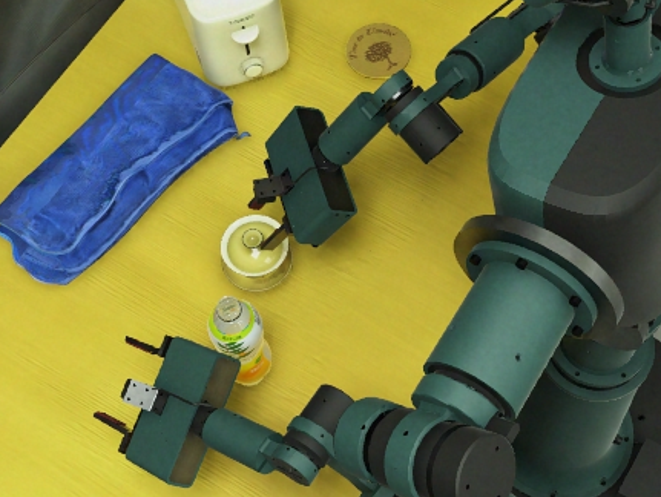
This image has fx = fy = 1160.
Input: ok so the spot at column 43, row 479 and the brown coaster @ column 365, row 51, which one is further away from the camera in this shot
Output: The brown coaster @ column 365, row 51
Input: ok so the spot at column 229, row 26 and the spot at column 373, row 474, which one is further away from the camera in this shot
Output: The spot at column 229, row 26
Input: ok so the spot at column 161, row 43 and the spot at column 499, row 169, which one is further away from the camera in this shot
Output: The spot at column 161, row 43
Input: ok so the spot at column 381, row 197 and the spot at column 447, row 117, which one is further away from the camera in this shot
Output: The spot at column 381, row 197
Input: Calculate the distance from the brown coaster @ column 365, row 51 to the spot at column 229, row 26.
Output: ~23 centimeters
Input: For this image, determine the depth of the blue towel @ column 143, row 161.
Output: ~162 centimeters
Input: How far is it from the spot at column 381, row 197 over to the blue towel @ column 143, row 161?
Output: ~34 centimeters
